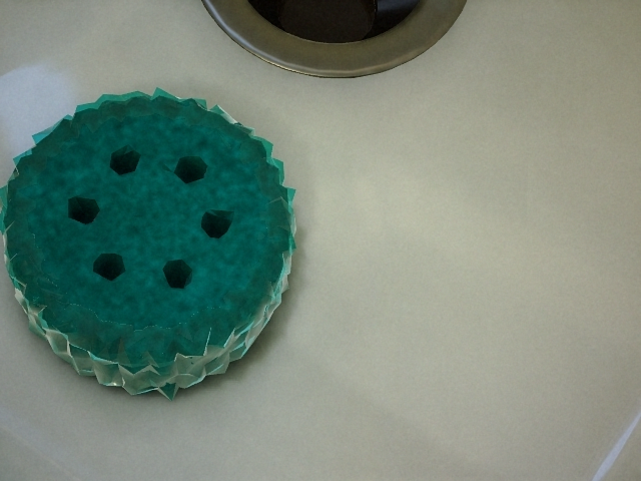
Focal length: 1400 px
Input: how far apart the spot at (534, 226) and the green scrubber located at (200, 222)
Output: approx. 13.0 cm
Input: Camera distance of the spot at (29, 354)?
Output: approx. 49.3 cm
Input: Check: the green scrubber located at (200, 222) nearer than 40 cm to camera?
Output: no
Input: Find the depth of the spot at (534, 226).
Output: approx. 52.5 cm
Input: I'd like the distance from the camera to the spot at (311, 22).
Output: approx. 62.3 cm
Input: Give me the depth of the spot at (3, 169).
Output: approx. 52.1 cm
